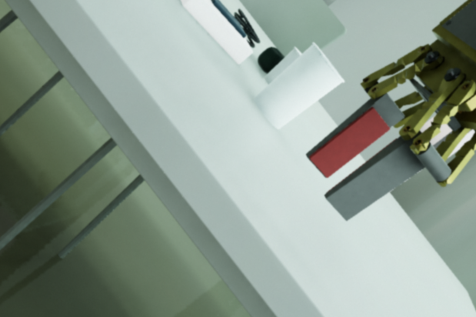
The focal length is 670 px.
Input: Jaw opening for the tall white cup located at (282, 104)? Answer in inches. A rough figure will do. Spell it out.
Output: Two inches.
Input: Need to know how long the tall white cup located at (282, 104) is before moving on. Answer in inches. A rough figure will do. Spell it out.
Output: Four inches.
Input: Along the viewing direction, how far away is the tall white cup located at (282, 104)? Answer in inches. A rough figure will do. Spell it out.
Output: Twenty-nine inches.
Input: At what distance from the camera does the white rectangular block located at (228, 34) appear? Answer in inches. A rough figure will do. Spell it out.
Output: Thirty-two inches.
